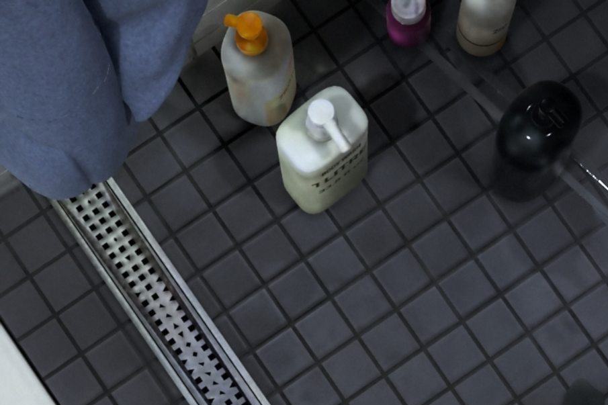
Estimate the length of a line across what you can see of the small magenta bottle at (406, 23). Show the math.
Physical size ≈ 4.7 cm
Opposite edges: (386, 23), (430, 23)
Apparent size = 430 - 386 = 44 px
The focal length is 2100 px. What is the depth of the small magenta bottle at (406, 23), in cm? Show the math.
Distance = focal length · physical size / apparent size = 2100 · 4.7 / 44 = 224.3 cm
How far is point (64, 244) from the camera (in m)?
2.268
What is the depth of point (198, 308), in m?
2.254
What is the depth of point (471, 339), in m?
2.247
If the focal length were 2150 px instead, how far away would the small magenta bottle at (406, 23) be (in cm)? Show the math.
Distance = focal length · physical size / apparent size = 2150 · 4.7 / 44 = 229.7 cm
